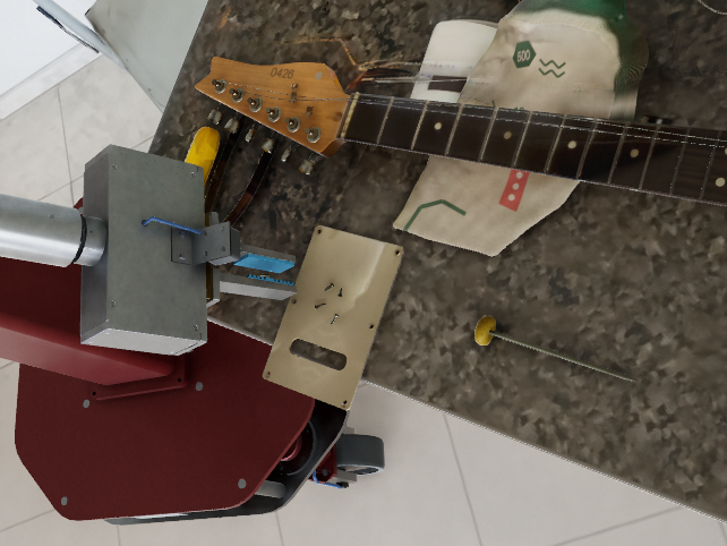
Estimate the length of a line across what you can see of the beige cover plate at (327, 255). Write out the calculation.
Actual size: about 13.8 cm
Opposite edges: (305, 394), (360, 235)
Size in the image = sqrt((360 - 305)^2 + (394 - 235)^2) = 168 px
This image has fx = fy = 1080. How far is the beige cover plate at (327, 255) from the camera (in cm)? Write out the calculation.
Distance = focal length * actual size / size in the image = 1080 * 13.8 / 168 = 88.7 cm
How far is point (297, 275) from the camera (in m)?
0.922
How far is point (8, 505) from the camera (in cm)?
204.7
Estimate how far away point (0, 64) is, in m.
2.242
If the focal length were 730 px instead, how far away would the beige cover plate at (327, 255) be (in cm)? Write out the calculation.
Distance = focal length * actual size / size in the image = 730 * 13.8 / 168 = 60.0 cm
